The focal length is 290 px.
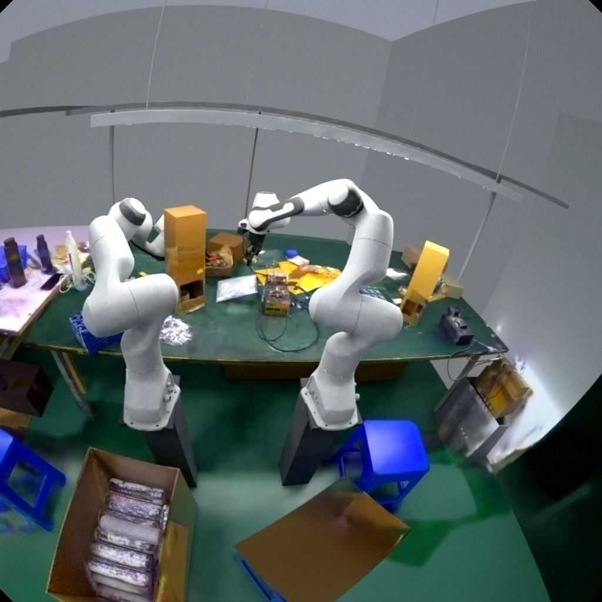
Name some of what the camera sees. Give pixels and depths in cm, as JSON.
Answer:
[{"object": "bubble wrap roll", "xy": [156, 534], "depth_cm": 69.1}, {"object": "blue stool", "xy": [388, 444], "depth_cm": 111.6}, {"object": "cardboard sheet", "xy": [311, 535], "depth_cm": 74.0}, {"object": "boxy machine", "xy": [278, 290], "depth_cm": 127.9}, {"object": "tall cardboard box", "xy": [186, 254], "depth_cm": 103.1}]

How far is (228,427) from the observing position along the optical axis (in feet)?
4.998

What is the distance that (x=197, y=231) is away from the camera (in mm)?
1016

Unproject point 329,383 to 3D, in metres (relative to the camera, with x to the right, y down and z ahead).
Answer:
(0.085, 0.244, 0.829)

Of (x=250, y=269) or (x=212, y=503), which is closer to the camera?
(x=212, y=503)

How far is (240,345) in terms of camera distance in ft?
3.489

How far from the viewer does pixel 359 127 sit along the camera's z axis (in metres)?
1.151

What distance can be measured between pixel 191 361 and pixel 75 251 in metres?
0.776

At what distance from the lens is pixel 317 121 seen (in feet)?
4.302

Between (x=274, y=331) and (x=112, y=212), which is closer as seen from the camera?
(x=112, y=212)

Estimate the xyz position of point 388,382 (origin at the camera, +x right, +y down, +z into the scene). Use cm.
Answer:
(66.5, 61.6, 204.6)

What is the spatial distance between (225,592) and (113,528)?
0.569 meters

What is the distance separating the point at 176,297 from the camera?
2.180 ft

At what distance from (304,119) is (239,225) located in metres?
0.691

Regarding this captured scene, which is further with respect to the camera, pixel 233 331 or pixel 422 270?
pixel 422 270

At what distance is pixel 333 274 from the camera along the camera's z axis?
166.1 centimetres

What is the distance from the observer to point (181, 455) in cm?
94.3

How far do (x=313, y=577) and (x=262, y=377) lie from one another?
1.344 metres
